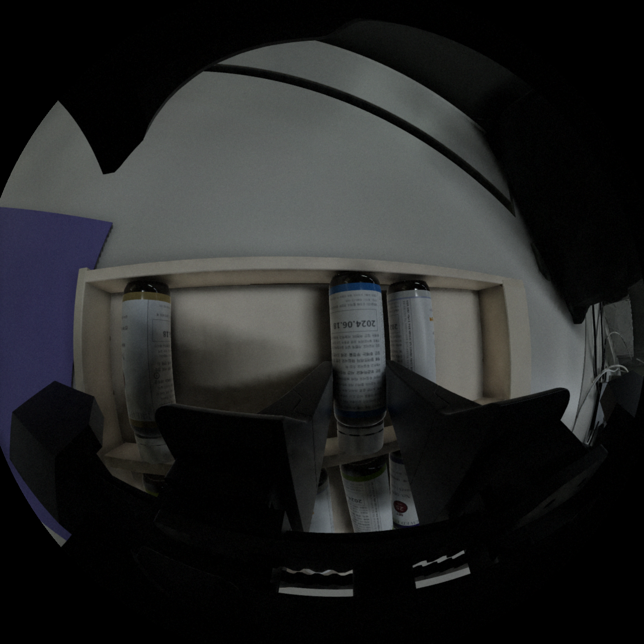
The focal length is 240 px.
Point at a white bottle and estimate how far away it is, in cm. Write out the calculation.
Location: (356, 384)
Endpoints: (354, 271), (361, 427)
Size in the image = √((361 - 354)² + (427 - 271)²) = 156 px
Real size ≈ 6.5 cm
Depth = focal length × real size / size in the image = 240 × 6.5 / 156 = 10.0 cm
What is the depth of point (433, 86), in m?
0.195
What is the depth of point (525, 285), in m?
0.184
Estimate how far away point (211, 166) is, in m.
0.113
